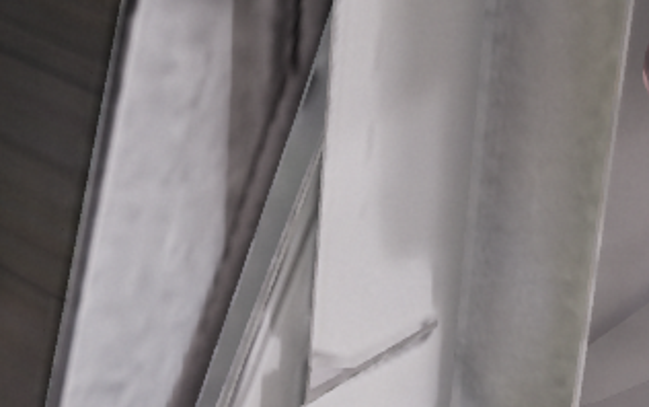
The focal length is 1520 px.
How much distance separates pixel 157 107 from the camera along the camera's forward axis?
144mm

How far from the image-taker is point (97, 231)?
0.472 feet

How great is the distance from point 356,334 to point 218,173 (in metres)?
0.024

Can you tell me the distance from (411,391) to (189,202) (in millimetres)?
40

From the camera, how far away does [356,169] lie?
0.153m

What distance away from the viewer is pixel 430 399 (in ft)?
0.593

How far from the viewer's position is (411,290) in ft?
0.554

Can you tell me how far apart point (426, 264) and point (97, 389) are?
0.131ft

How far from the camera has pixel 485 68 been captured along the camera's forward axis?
0.534ft

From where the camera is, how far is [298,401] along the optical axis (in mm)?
169

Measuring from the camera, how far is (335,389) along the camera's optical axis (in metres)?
0.164

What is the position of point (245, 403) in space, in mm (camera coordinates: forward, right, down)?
(161, -8, 21)

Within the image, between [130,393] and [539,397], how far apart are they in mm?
48

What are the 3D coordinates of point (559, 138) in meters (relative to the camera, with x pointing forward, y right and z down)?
(0.159, 0.025, -0.007)

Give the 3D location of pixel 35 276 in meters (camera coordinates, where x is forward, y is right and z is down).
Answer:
(0.146, -0.028, 0.007)

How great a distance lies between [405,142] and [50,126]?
3.7 cm

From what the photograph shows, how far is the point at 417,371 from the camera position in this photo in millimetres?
176
